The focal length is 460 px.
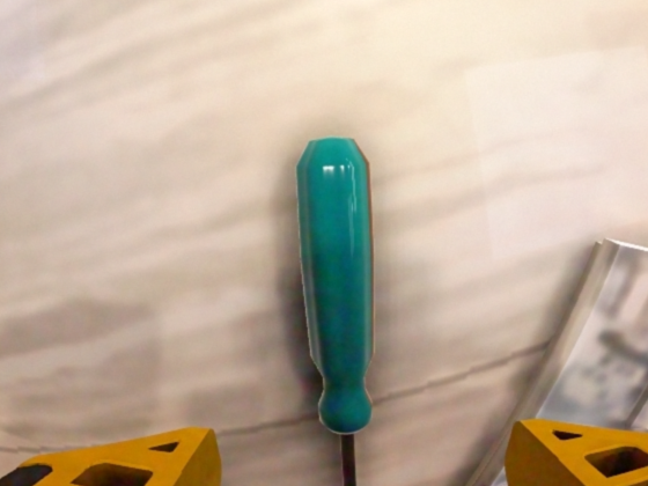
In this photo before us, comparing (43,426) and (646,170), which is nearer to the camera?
(646,170)

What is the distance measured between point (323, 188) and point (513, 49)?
0.077m

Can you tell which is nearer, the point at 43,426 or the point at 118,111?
the point at 118,111

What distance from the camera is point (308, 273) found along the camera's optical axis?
13.3 centimetres

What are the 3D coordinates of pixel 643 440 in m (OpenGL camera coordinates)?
(0.054, -0.037, -0.062)

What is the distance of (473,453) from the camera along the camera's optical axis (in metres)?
0.167

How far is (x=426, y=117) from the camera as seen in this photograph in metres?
0.136

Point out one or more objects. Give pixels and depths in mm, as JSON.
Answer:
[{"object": "teal handled screwdriver", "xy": [347, 337], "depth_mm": 133}]

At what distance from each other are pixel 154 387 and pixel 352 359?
7.9cm

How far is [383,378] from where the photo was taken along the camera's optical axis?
0.520 feet

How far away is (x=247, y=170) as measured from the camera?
0.141 metres

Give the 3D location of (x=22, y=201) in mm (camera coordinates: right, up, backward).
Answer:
(-111, 11, -146)

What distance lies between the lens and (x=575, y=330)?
13.9 centimetres

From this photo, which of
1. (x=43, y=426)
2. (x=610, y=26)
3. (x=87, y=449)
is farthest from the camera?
(x=43, y=426)

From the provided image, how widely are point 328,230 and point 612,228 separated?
4.10 inches

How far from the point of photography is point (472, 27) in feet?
0.421

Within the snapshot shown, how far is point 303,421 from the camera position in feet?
0.537

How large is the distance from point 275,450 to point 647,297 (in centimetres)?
14.6
